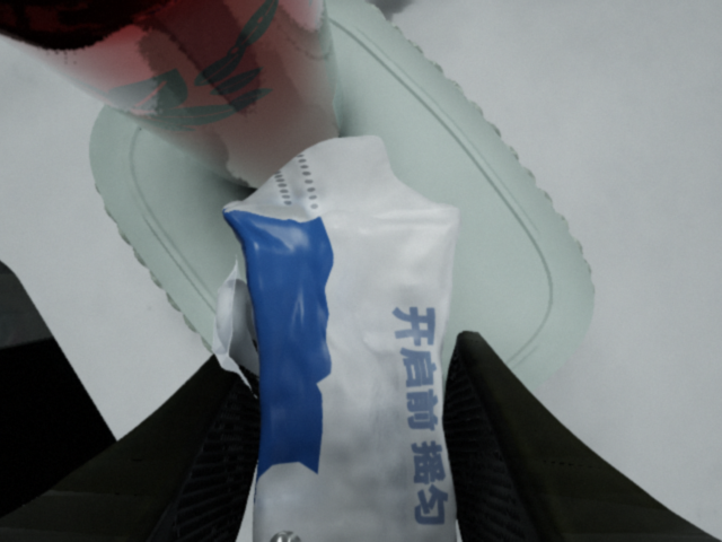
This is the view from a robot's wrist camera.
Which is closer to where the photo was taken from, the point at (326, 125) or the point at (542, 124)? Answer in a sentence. Between the point at (326, 125) and the point at (542, 124), the lens is nearest to the point at (326, 125).
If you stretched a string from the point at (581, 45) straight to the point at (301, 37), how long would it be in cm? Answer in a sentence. Measured in 3D, the distance from the point at (581, 45) to the point at (301, 37) is 25.5cm.
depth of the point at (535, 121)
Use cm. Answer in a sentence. The depth at the point at (535, 121) is 31.4cm.
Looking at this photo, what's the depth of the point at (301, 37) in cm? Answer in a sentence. The range from the camera to the point at (301, 37) is 10.9cm.
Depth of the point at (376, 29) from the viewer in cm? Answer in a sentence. Seen from the camera, the point at (376, 29) lies at a depth of 21.1cm.
